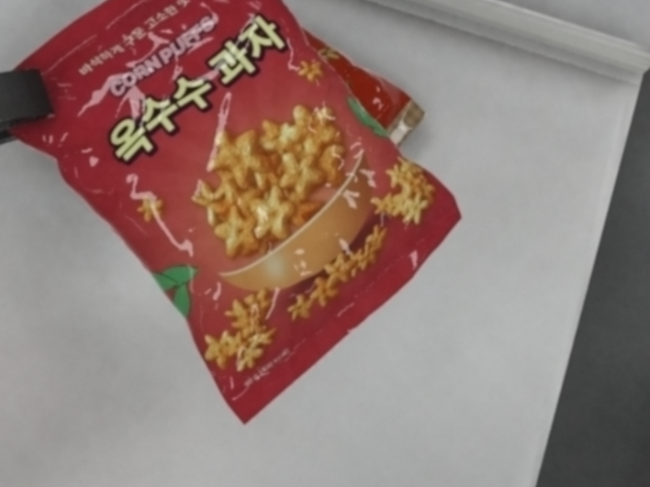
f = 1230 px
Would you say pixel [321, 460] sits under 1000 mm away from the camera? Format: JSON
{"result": true}

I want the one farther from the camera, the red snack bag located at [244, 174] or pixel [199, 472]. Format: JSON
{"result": "pixel [199, 472]"}

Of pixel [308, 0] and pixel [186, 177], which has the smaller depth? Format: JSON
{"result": "pixel [186, 177]"}

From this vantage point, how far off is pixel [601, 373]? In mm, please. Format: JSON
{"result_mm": 1636}

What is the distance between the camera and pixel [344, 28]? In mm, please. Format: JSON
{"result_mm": 906}

